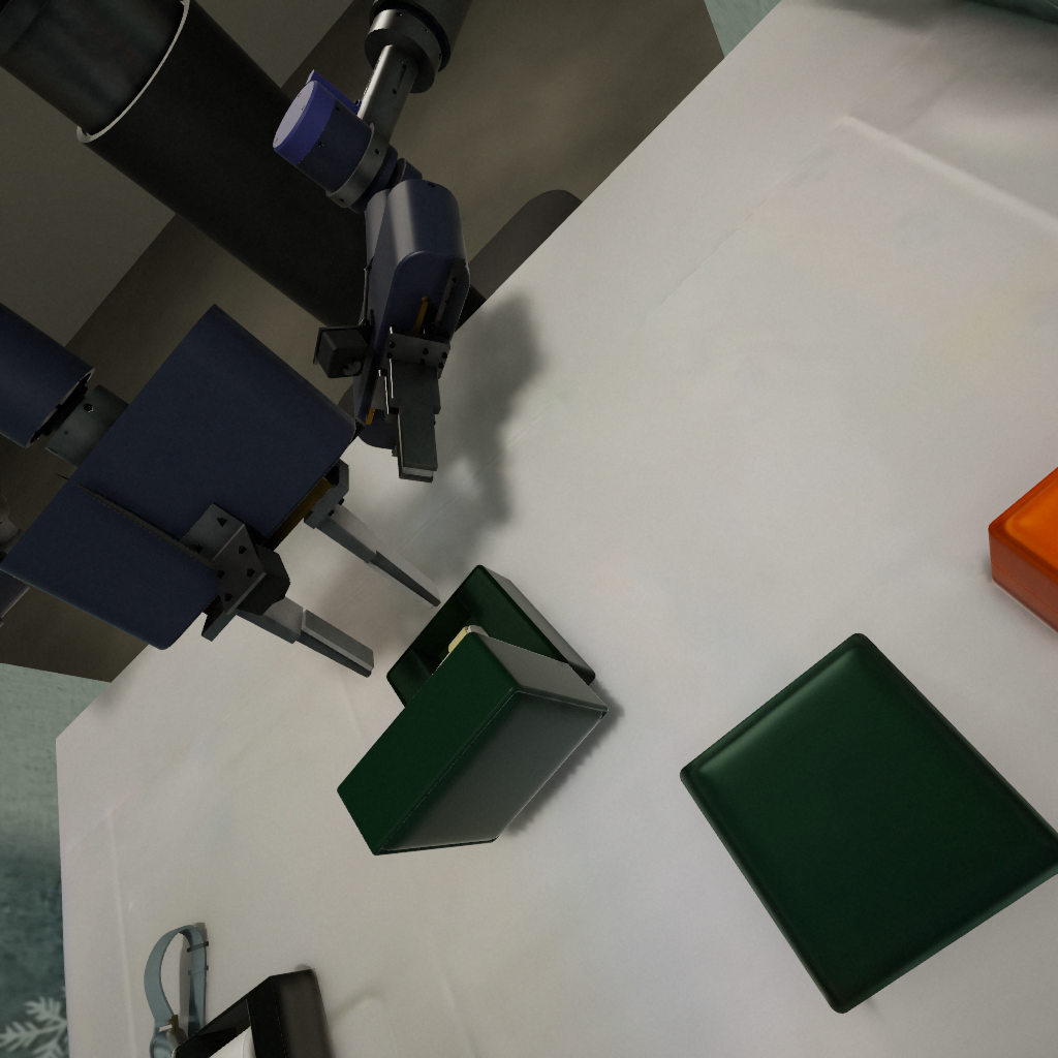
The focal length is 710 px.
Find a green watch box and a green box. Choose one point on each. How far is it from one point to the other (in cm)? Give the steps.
Green watch box: at (463, 747), depth ≈ 31.1 cm
Green box: at (947, 835), depth ≈ 26.0 cm
Difference across the image ≈ 18.3 cm
Depth difference = 31.1 − 26.0 = 5.1 cm
Total distance = √(difference across the image² + depth difference²) = √(18.3² + 5.1²) = 19.0 cm
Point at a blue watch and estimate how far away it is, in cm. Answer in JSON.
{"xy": [197, 989], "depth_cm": 52.5}
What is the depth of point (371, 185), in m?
0.56
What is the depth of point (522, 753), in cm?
34.6
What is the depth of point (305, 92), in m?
0.53
